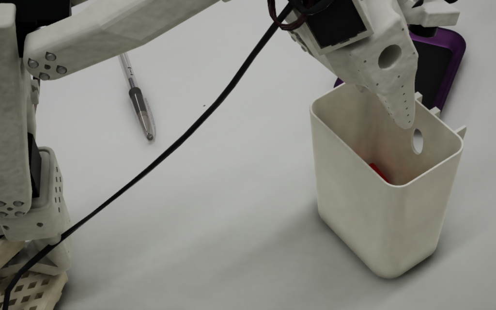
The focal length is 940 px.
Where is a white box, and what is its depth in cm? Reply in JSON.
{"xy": [403, 215], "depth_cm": 58.0}
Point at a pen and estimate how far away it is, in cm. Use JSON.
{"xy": [124, 62], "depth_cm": 78.1}
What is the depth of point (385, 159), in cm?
66.5
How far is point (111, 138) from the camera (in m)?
0.74
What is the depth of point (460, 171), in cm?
69.8
